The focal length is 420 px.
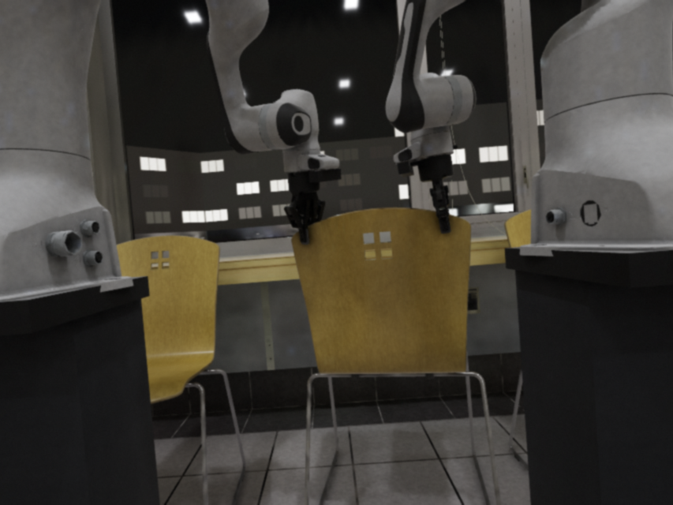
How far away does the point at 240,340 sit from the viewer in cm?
197.6

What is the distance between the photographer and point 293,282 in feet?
6.48

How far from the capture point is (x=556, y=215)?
41.3cm

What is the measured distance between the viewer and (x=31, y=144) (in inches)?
15.06

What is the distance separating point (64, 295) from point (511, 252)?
453mm

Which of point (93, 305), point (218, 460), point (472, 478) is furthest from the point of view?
point (218, 460)

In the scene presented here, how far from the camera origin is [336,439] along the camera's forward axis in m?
1.50

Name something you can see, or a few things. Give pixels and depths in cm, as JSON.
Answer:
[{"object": "wooden chair", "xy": [427, 293], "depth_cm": 99.9}]

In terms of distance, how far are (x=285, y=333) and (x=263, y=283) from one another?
0.26 metres

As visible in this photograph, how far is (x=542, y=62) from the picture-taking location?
45.2 centimetres

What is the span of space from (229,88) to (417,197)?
157.7cm

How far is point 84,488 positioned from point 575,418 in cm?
46.5

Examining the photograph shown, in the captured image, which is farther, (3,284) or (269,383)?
(269,383)

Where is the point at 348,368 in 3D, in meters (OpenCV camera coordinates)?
(0.029, 0.301, 1.076)

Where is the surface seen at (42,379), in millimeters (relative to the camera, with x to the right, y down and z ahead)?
(-266, 116, 365)

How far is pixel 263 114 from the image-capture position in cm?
84.8

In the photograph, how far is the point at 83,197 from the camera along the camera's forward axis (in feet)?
1.37

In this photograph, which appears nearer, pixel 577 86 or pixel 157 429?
pixel 577 86
